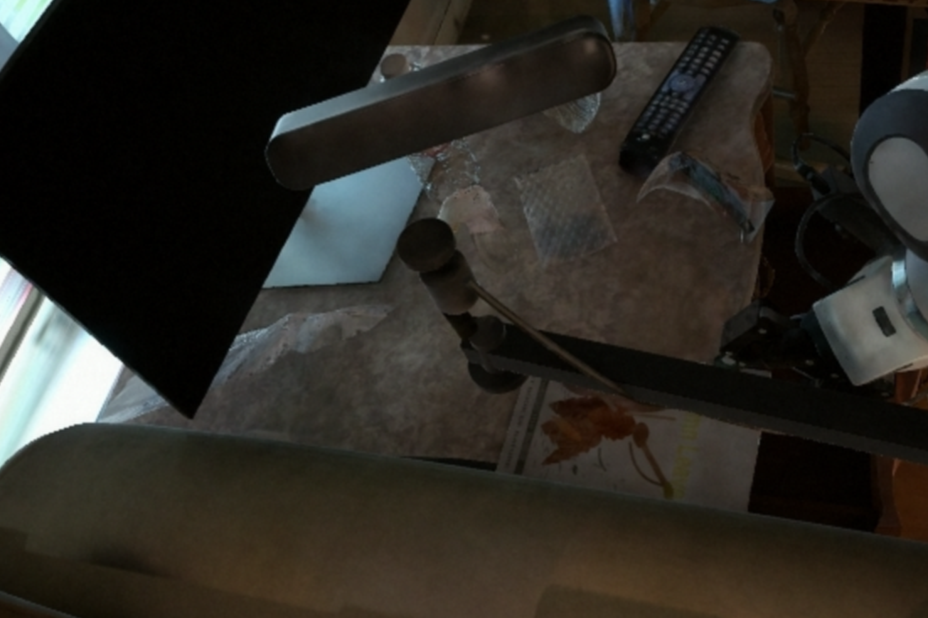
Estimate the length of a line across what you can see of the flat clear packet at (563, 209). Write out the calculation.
True size ≈ 8.2 cm
Endpoints: (528, 223), (600, 196)
Size in the image = sqrt((600 - 528)^2 + (223 - 196)^2) = 77 px
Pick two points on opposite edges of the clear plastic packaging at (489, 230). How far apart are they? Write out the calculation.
True size ≈ 9.6 cm
Endpoints: (453, 194), (518, 259)
Size in the image = sqrt((518 - 453)^2 + (259 - 194)^2) = 92 px
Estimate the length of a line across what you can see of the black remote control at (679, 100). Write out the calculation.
True size ≈ 4.7 cm
Endpoints: (658, 87), (693, 110)
Size in the image = sqrt((693 - 658)^2 + (110 - 87)^2) = 42 px
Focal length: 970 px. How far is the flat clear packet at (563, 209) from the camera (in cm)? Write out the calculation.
Depth = focal length * true size / size in the image = 970 * 8.2 / 77 = 103.3 cm
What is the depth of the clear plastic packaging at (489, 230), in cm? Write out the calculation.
Depth = focal length * true size / size in the image = 970 * 9.6 / 92 = 101.2 cm
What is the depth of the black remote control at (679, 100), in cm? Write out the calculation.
Depth = focal length * true size / size in the image = 970 * 4.7 / 42 = 108.5 cm
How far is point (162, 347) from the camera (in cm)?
83.0
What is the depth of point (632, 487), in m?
0.86
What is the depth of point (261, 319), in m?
1.07
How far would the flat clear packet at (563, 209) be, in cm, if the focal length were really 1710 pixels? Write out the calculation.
Depth = focal length * true size / size in the image = 1710 * 8.2 / 77 = 182.1 cm
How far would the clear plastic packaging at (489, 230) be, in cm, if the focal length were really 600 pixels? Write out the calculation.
Depth = focal length * true size / size in the image = 600 * 9.6 / 92 = 62.6 cm
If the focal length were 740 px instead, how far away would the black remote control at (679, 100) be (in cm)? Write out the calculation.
Depth = focal length * true size / size in the image = 740 * 4.7 / 42 = 82.8 cm
